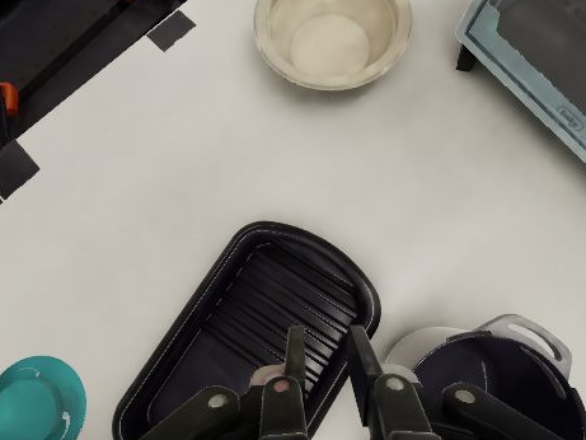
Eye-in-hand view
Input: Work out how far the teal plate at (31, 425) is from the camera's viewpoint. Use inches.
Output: 9.7 in
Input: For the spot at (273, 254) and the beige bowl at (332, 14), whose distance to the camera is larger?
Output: the beige bowl at (332, 14)
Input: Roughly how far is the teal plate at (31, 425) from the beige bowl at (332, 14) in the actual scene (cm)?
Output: 51.9 cm
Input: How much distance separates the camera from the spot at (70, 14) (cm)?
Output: 42.7 cm
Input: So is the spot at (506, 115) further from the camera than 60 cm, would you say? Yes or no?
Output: no
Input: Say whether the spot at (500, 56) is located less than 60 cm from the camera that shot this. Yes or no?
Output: yes
